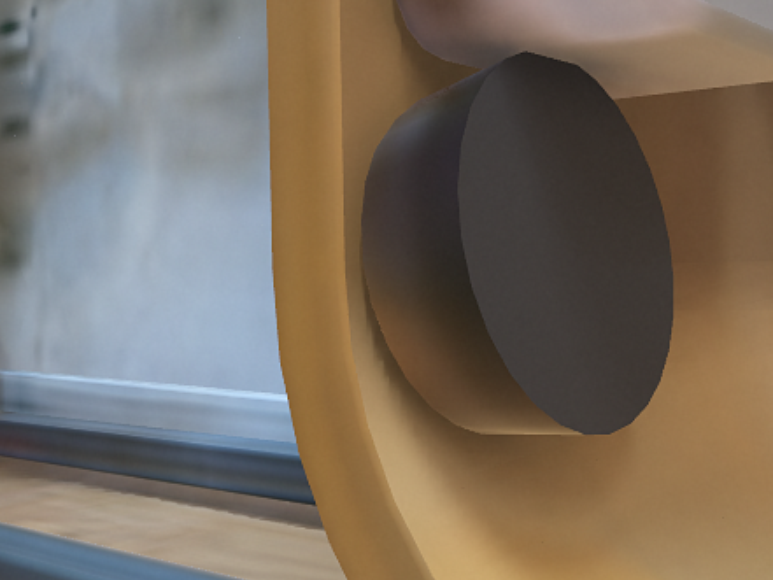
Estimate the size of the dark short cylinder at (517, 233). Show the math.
Physical size ≈ 5.6 cm
Edge pixels: (517, 54), (517, 434)
Size in pixels = 434 - 54 = 380 px
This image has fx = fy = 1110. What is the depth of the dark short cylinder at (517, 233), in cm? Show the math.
Distance from the camera = focal length × physical size / size in pixels = 1110 × 5.6 / 380 = 16.4 cm
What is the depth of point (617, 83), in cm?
19.7
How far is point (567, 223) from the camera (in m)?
0.17
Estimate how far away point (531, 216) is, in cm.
16.1
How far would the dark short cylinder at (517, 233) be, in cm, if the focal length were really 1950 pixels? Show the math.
Distance from the camera = focal length × physical size / size in pixels = 1950 × 5.6 / 380 = 28.7 cm
